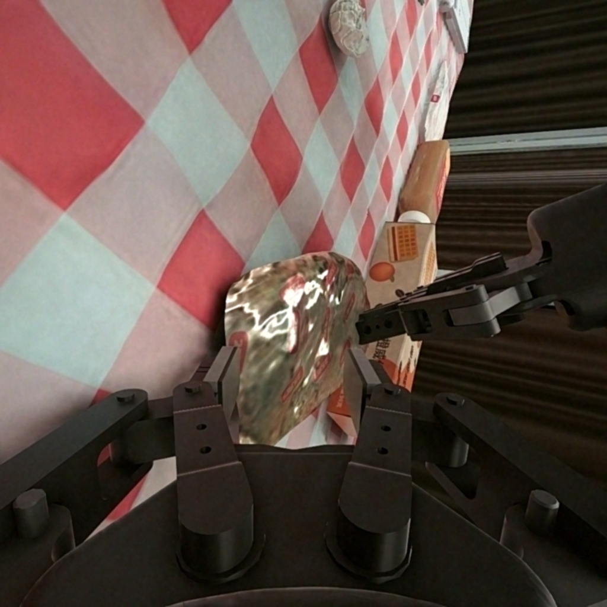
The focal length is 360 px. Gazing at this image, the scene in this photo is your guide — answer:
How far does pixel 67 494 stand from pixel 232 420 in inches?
4.51

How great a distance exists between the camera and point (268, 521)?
6.6cm

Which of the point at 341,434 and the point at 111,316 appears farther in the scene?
the point at 341,434

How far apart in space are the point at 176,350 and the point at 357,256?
226 millimetres

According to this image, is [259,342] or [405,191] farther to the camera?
[405,191]

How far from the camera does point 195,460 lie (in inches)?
2.87

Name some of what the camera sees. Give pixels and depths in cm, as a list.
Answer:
- brown juice bottle (424, 181): 43.9 cm
- long white holder (457, 31): 59.0 cm
- white packet (434, 123): 50.6 cm
- crumpled white ball (352, 45): 22.8 cm

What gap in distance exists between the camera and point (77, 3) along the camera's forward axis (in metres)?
0.098

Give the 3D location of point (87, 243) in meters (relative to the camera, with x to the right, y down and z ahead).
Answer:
(-0.067, -0.019, 0.111)

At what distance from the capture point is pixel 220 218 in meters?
0.161

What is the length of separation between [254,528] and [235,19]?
19.0cm

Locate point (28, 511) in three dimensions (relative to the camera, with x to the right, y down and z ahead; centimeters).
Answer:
(-5.2, 3.9, 6.7)

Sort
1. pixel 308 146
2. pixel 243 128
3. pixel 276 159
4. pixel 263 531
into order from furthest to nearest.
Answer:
pixel 308 146
pixel 276 159
pixel 243 128
pixel 263 531

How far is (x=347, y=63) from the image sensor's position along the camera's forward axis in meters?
0.263

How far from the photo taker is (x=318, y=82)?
224 mm

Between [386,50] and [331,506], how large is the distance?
381 mm

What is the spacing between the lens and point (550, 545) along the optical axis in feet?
0.231

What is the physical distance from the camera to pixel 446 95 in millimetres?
549
